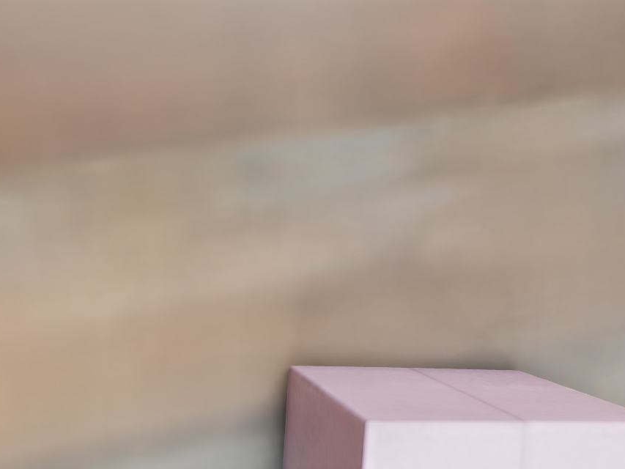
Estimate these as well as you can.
1. So which is further, point (619, 410) or point (308, 275)?
a: point (619, 410)
b: point (308, 275)
b
2. Would point (199, 176) be more than 30 centimetres from the camera in this shot?
a: No
b: Yes
a
3. dist point (199, 176) to point (89, 388)?
a: 18 centimetres
b: 4 centimetres
c: 9 centimetres
b
4. What's the camera's distance to point (89, 388)?
a: 8 centimetres
b: 17 centimetres
c: 35 centimetres
b
5. Work out how far point (385, 391) is from the camera's viewpoint.
a: 15 centimetres
b: 4 centimetres
c: 6 centimetres
d: 9 centimetres
a
